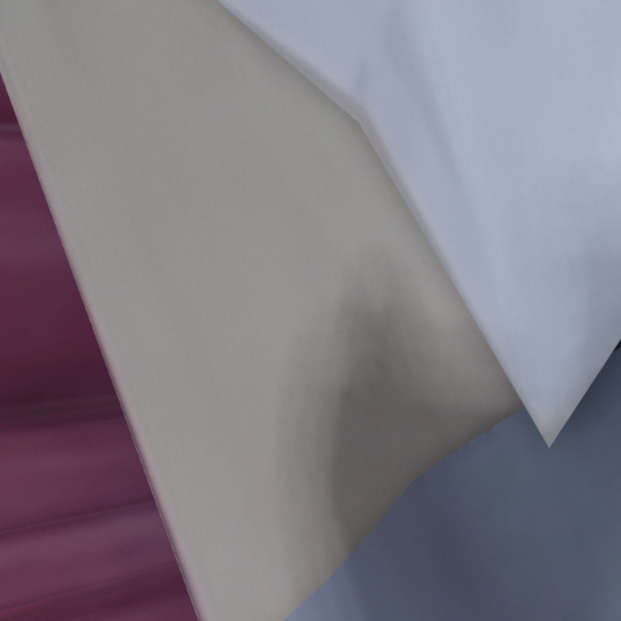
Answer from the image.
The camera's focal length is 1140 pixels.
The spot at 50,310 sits fifty-nine centimetres from the camera.
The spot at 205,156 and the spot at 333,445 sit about ten centimetres from each other.
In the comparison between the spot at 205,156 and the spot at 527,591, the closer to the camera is the spot at 527,591.
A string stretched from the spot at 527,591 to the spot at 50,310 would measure thirty-eight centimetres.
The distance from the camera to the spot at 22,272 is fifty-eight centimetres.
